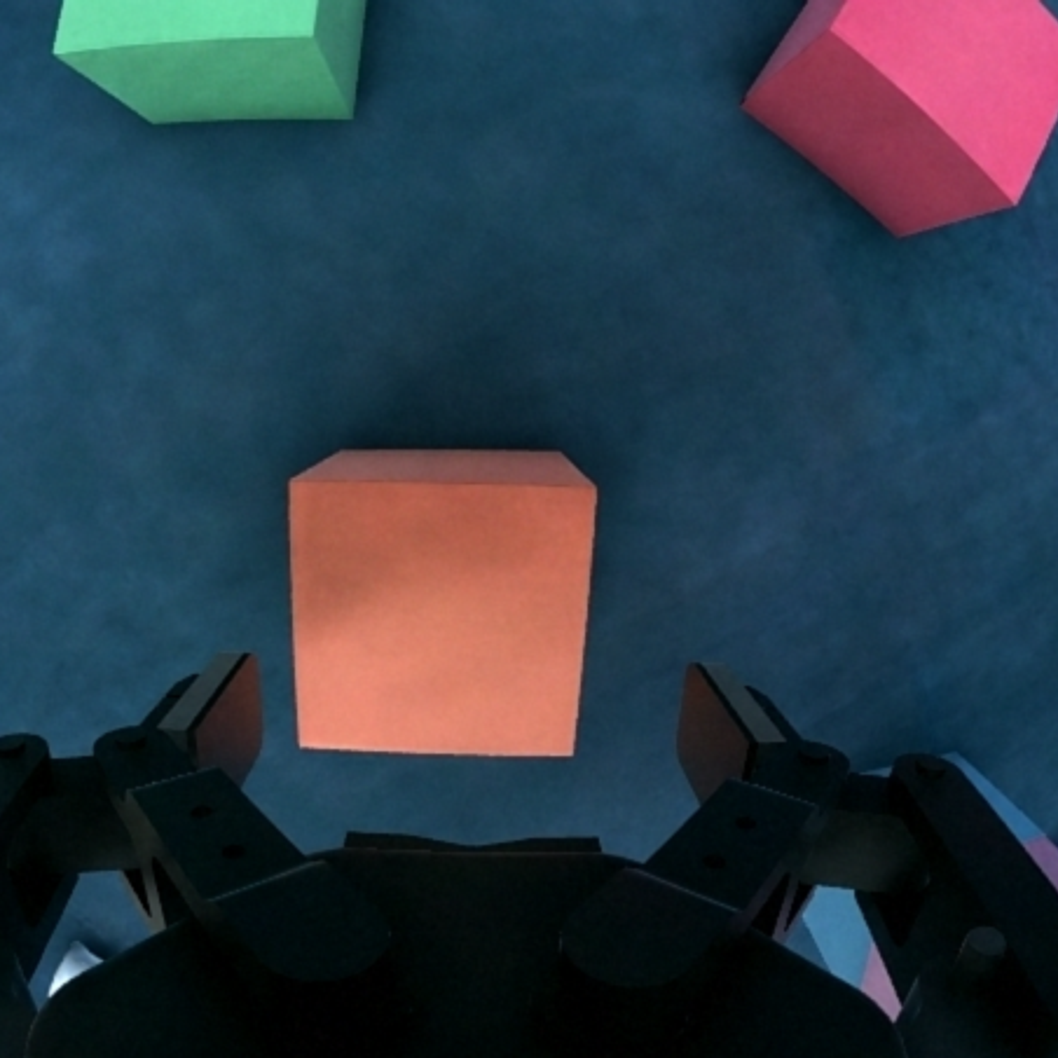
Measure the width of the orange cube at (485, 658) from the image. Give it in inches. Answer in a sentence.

The span of the orange cube at (485, 658) from edge to edge is 2.8 inches.

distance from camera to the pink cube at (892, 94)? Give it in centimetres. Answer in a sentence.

Measured from the camera, the pink cube at (892, 94) is 14.9 centimetres away.

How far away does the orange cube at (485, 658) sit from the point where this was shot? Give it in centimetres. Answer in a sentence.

Relative to the camera, the orange cube at (485, 658) sits at a depth of 18.4 centimetres.

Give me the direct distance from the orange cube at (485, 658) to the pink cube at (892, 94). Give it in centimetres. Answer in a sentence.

The distance of the orange cube at (485, 658) from the pink cube at (892, 94) is about 18.4 centimetres.

